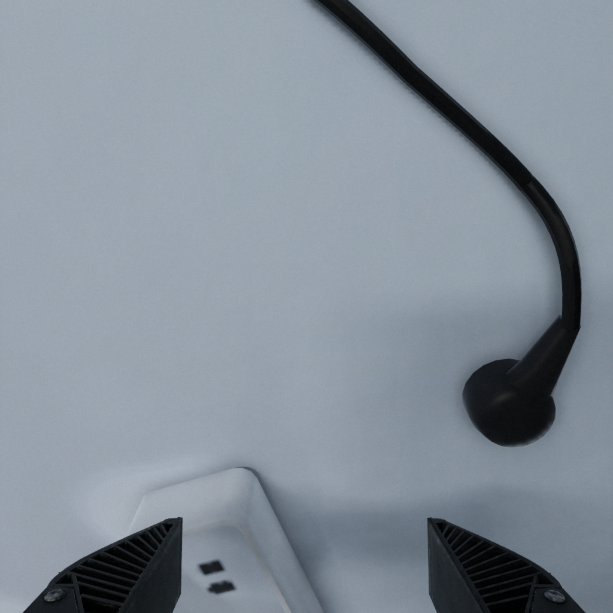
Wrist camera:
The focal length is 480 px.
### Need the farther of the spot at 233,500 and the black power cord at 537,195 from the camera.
spot at 233,500

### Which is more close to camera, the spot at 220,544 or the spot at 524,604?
spot at 524,604

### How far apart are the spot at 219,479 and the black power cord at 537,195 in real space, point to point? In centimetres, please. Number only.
18.0

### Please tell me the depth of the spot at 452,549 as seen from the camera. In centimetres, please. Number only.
14.4

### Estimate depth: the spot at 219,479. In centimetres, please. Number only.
22.2

